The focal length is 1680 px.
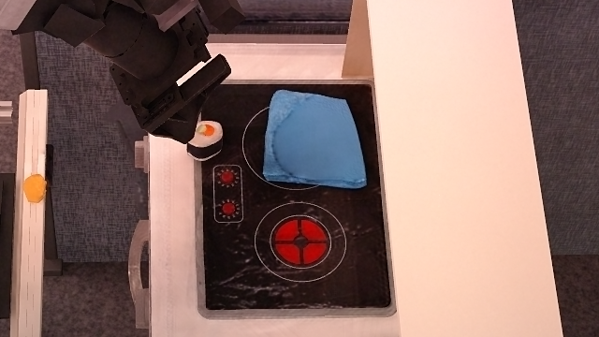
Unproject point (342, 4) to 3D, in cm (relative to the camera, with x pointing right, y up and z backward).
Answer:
(4.8, 18.4, -188.7)

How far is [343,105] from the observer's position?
5.764ft

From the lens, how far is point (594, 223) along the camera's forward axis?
92.68 inches

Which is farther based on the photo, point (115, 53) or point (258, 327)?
point (258, 327)

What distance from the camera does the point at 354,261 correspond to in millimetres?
1669

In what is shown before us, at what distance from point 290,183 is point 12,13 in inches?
16.19

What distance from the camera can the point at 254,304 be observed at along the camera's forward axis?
1.636 m

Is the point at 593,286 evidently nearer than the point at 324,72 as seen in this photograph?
No

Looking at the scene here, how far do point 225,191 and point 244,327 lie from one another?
15.1 centimetres

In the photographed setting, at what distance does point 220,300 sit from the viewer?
163.6 cm

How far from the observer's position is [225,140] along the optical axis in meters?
1.733

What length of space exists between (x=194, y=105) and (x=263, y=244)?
16.6 centimetres

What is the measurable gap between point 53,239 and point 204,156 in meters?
0.646

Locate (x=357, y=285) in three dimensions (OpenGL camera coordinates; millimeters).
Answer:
(57, -115, -1656)

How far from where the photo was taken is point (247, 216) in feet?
5.536

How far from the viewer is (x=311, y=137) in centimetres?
173.3

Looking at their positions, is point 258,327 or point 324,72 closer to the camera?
point 258,327
